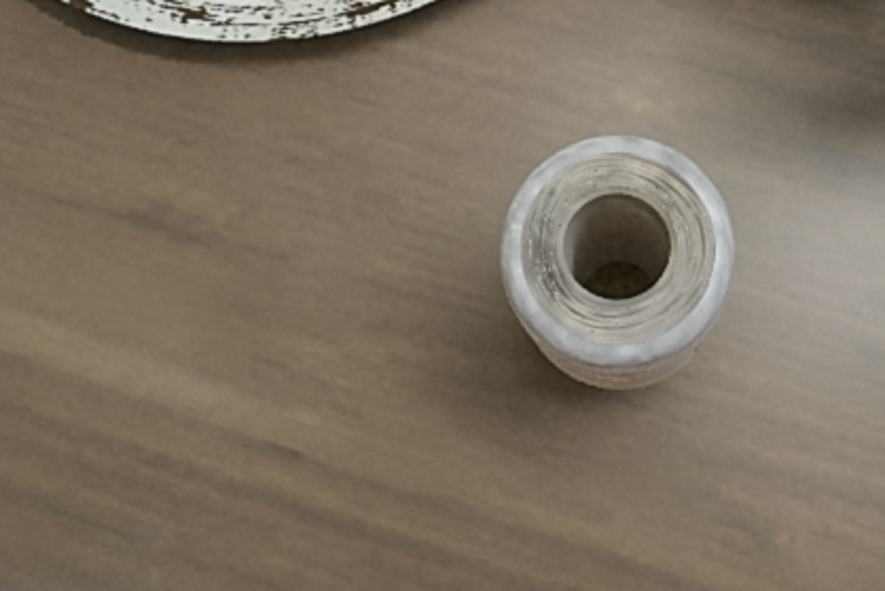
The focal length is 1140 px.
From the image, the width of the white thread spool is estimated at 4.9cm.
